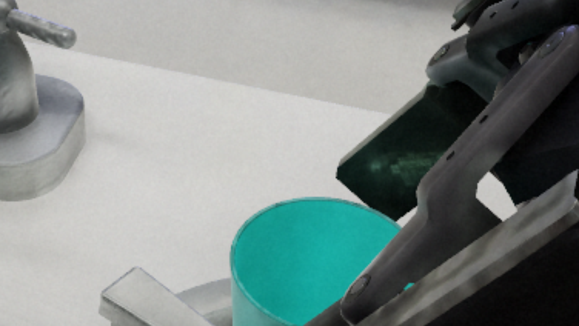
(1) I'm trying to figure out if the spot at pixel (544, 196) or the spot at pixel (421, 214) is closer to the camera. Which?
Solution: the spot at pixel (544, 196)
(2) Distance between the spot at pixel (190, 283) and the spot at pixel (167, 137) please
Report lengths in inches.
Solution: around 3.1 inches
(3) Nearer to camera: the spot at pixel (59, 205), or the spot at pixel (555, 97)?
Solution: the spot at pixel (555, 97)
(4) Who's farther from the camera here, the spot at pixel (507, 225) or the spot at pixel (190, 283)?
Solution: the spot at pixel (190, 283)
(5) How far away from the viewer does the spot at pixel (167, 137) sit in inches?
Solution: around 17.8 inches
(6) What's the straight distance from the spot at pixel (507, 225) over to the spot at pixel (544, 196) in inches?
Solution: around 0.3 inches
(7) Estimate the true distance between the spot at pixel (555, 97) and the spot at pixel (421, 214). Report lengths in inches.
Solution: around 1.3 inches
